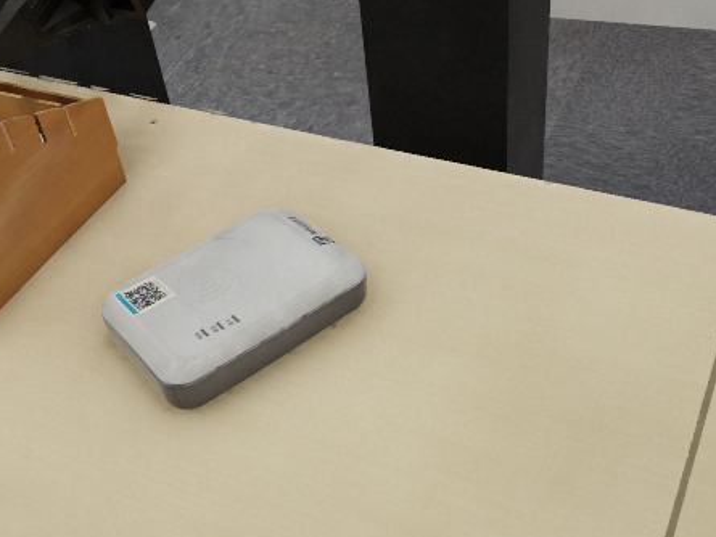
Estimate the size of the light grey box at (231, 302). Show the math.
Actual size ~ 12.6 cm
Edge pixels: (133, 362), (334, 240)
Apparent size = sqrt((334 - 133)**2 + (362 - 240)**2) = 235 px
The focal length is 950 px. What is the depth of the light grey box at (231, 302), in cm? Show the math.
Distance = focal length * actual size / apparent size = 950 * 12.6 / 235 = 50.9 cm
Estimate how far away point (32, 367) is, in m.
0.51
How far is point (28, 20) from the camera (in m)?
0.53
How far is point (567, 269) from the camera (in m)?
0.54
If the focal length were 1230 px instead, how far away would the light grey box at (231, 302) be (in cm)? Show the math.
Distance = focal length * actual size / apparent size = 1230 * 12.6 / 235 = 65.9 cm
